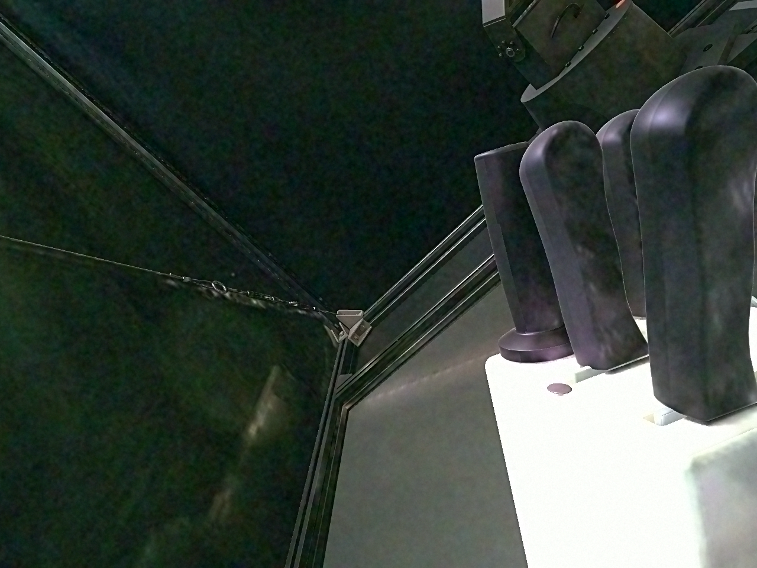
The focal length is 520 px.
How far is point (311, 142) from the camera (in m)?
0.670
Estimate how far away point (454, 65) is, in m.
0.672
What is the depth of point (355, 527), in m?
0.403
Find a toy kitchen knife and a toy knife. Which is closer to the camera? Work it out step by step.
Toy kitchen knife: pixel (585, 298), depth ≈ 11.1 cm
Toy knife: pixel (692, 207), depth ≈ 7.6 cm
Comparison: 7.6 < 11.1
Closer to the camera: toy knife
